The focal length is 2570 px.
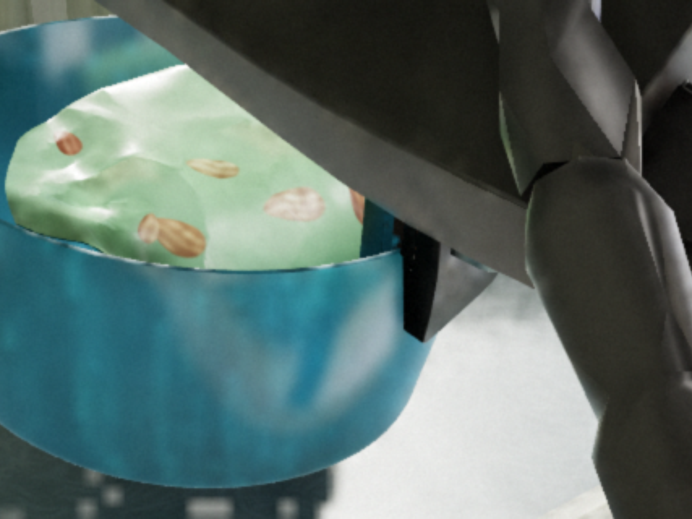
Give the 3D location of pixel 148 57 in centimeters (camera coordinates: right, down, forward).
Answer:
(-4.1, -4.2, 52.9)

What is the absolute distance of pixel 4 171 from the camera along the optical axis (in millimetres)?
513

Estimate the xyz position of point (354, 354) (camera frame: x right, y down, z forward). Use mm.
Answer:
(1, 16, 441)

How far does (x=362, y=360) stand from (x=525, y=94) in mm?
239

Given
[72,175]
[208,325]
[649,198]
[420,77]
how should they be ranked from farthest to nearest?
1. [72,175]
2. [208,325]
3. [420,77]
4. [649,198]

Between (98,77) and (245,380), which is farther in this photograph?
(98,77)

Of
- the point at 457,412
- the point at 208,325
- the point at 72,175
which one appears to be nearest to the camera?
the point at 208,325

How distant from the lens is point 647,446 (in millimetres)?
188

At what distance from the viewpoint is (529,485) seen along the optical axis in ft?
1.61

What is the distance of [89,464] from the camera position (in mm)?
449

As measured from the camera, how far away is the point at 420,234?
1.399ft

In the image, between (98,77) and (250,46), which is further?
(98,77)

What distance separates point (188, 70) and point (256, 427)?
0.08 m

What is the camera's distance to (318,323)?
432mm

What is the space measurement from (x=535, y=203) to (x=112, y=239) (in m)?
0.25

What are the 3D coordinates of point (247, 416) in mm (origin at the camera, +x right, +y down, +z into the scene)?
(-17, 27, 439)

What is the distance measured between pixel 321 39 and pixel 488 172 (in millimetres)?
22

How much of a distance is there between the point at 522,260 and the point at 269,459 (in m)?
0.20

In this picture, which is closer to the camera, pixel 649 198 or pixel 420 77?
pixel 649 198

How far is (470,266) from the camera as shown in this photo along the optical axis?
0.44 m

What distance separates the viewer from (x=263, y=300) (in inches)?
16.70

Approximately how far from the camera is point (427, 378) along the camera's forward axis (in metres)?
0.54

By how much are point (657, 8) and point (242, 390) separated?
0.651 ft
